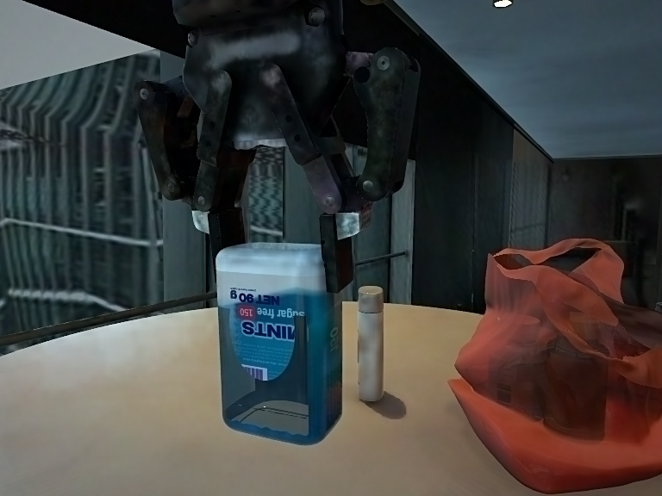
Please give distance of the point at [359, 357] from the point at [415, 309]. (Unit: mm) 445 mm
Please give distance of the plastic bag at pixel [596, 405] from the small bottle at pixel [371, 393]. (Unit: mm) 211 mm
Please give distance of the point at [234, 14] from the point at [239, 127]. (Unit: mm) 47 mm
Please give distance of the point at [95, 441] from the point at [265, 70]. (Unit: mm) 386 mm
